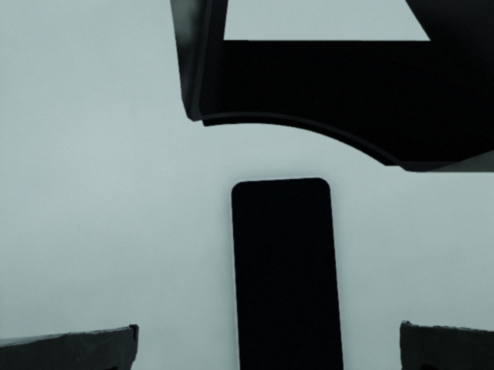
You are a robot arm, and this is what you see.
**Question:** Relative to where the hand is now, is pixel (311, 176) left or right?
**Answer:** Going by the photo, right.

**Question:** I need to point straight at pixel (309, 214). How much left/right, how much up/down?
**Answer:** Move 35 millimetres right and 41 millimetres up to align with pixel (309, 214).

**Question:** wrist cam: pixel (311, 176) above or below the jaws' center line, how far
**Answer:** I'd say 67 millimetres up.

**Question:** The black phone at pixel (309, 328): left or right of the hand?
**Answer:** Hmm, right.

**Question:** How far forward is pixel (309, 214), measured from the fingertips along where the gripper points?
**Answer:** I'd say 80 millimetres.

